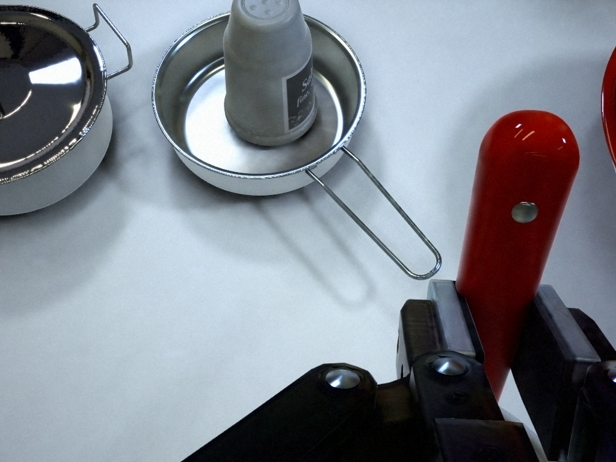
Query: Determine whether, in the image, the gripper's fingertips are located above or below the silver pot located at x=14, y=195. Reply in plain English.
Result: The gripper's fingertips appear below the silver pot located at x=14, y=195 in the image.
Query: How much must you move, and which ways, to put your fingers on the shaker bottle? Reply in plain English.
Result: The TCP reaches the shaker bottle after a tool-frame translation of 68 mm to the left, 40 mm up and 157 mm forward.
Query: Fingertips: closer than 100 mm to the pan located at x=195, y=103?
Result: no
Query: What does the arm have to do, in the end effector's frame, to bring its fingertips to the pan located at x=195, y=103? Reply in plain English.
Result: In the end effector's own frame, reaching the pan located at x=195, y=103 takes a move of 108 mm to the left, 12 mm up and 210 mm forward.
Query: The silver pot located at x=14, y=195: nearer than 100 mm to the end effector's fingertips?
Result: no
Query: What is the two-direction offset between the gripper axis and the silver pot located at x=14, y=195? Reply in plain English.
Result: In the tool frame, pointing the fingers straight at the silver pot located at x=14, y=195 calls for a shift of 174 mm to the left and 16 mm down.
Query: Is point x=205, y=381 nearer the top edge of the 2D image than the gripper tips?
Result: No.
